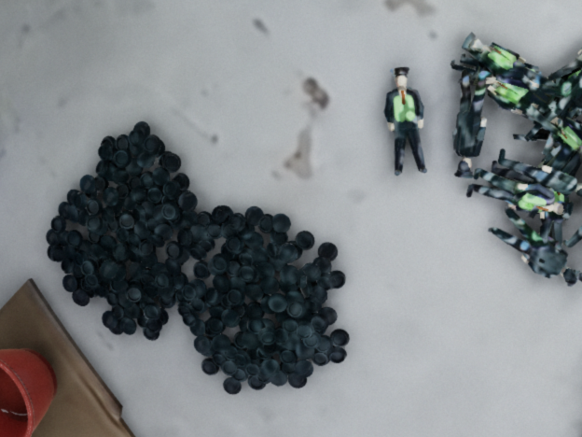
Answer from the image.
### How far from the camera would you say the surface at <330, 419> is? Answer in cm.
21.1 cm from the camera.

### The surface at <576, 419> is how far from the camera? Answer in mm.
Estimated at 197 mm.

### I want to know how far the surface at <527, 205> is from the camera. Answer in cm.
Estimated at 18.5 cm.

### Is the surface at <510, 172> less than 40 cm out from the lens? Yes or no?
Yes.

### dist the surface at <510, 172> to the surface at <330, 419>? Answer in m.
They're about 0.109 m apart.

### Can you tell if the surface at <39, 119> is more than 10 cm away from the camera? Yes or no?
Yes.

